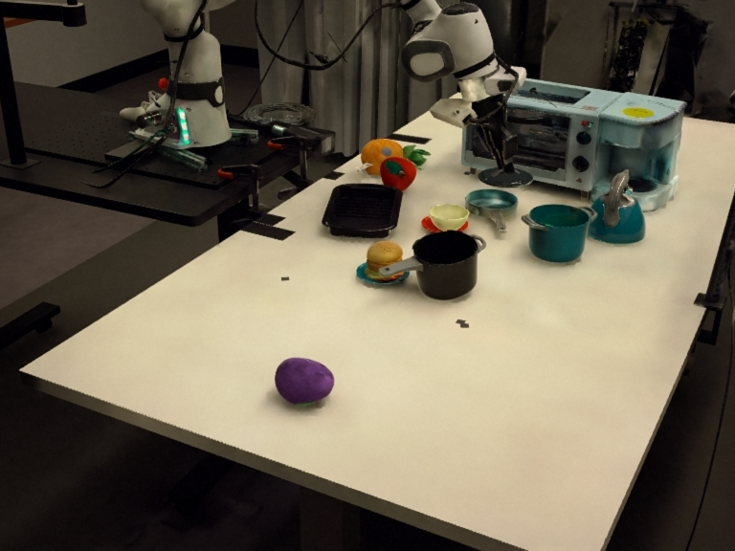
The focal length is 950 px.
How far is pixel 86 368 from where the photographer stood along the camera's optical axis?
58.92 inches

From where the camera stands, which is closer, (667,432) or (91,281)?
(667,432)

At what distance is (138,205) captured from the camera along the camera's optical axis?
1.939m

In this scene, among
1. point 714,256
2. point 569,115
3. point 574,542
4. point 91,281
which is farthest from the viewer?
point 91,281

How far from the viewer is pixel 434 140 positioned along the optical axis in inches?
97.85

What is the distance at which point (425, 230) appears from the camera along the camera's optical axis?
1977 mm

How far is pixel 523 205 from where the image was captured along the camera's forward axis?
82.58 inches

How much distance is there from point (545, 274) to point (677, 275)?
0.247 m

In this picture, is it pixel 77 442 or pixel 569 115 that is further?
pixel 77 442

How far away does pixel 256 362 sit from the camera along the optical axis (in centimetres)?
151.7

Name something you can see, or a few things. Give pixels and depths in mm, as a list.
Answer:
- red toy apple [401,168]: 2124 mm
- teal kettle [612,229]: 1906 mm
- dark round lid [497,180]: 1954 mm
- purple egg-shaped toy [291,372]: 1388 mm
- black ridged baking tray [357,217]: 2027 mm
- black saucepan [439,266]: 1654 mm

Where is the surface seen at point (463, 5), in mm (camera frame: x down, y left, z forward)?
(-516, -184, 1825)

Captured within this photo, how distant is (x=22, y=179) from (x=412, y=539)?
1.210m

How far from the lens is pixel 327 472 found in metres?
1.273

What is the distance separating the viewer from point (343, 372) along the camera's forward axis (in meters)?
1.491

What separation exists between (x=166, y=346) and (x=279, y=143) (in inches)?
31.13

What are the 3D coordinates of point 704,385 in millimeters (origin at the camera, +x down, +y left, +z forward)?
(326, -1002, 2849)

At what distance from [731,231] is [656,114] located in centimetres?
46.3
